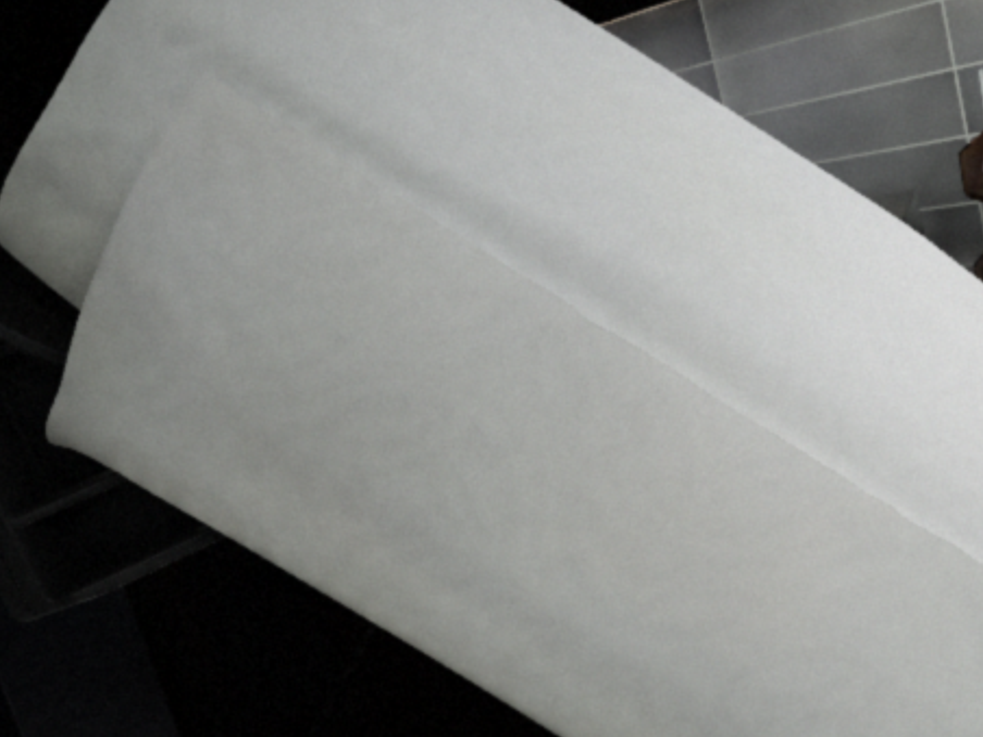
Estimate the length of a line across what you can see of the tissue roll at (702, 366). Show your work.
Actual size ≈ 14.2 cm
Opposite edges: (502, 701), (821, 169)
Size in pixels = √((821 − 502)² + (701 − 169)²) = 620 px
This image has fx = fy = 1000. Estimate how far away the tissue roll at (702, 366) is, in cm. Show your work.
Distance = focal length × actual size / size in pixels = 1000 × 14.2 / 620 = 22.9 cm
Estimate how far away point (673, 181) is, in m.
0.21
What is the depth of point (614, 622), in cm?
21.6
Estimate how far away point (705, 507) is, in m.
0.21
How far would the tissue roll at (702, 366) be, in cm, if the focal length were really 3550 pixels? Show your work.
Distance = focal length × actual size / size in pixels = 3550 × 14.2 / 620 = 81.3 cm
